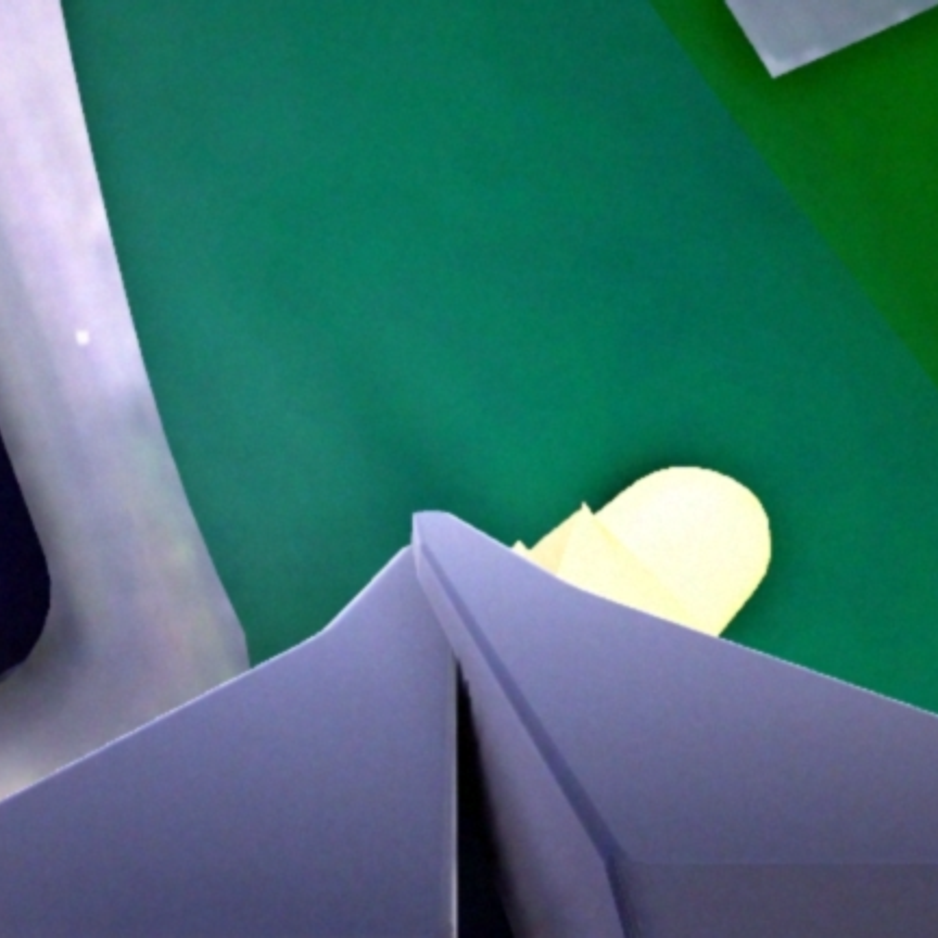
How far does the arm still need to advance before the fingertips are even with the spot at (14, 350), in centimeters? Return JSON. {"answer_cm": 13.3}
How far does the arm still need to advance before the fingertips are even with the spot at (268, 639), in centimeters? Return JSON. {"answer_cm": 10.9}
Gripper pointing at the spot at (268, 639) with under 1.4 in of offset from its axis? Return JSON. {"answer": false}
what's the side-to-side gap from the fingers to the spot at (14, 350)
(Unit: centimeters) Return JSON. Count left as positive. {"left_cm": 6.3}
